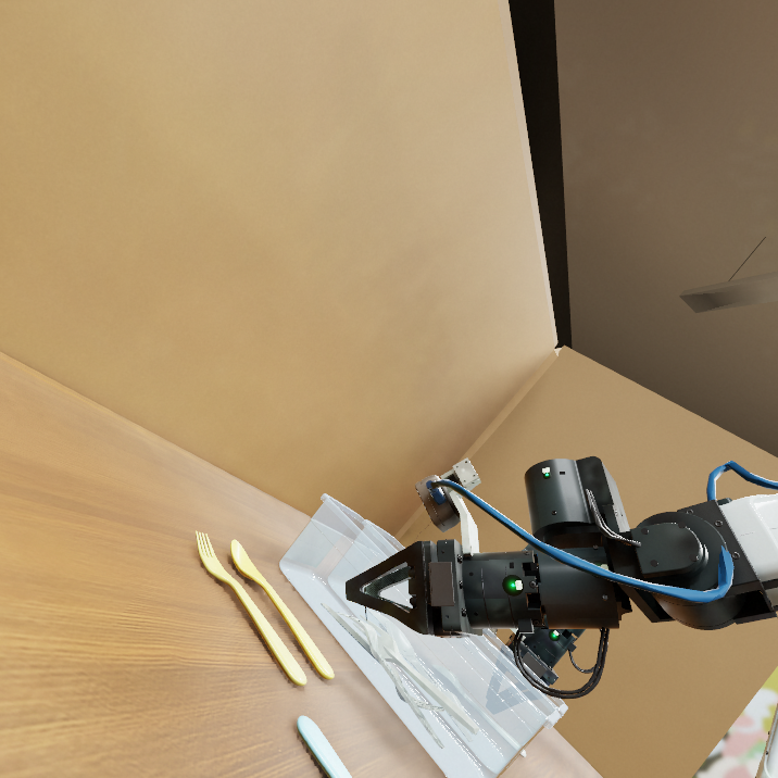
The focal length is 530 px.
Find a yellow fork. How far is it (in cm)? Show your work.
Position in the image: (279, 647)
Edges: (196, 538), (300, 685)
Apparent size = √((300 − 196)² + (685 − 538)²) = 180 px
Actual size ≈ 15.1 cm
Distance = focal length × actual size ÷ apparent size = 530 × 15.1 ÷ 180 = 44.5 cm
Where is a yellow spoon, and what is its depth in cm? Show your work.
Position in the image: (304, 638)
Edges: (230, 545), (330, 678)
Apparent size = √((330 − 230)² + (678 − 545)²) = 166 px
Actual size ≈ 15.4 cm
Distance = focal length × actual size ÷ apparent size = 530 × 15.4 ÷ 166 = 49.2 cm
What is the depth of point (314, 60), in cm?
58.9
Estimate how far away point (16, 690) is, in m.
0.212
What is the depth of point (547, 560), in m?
0.399
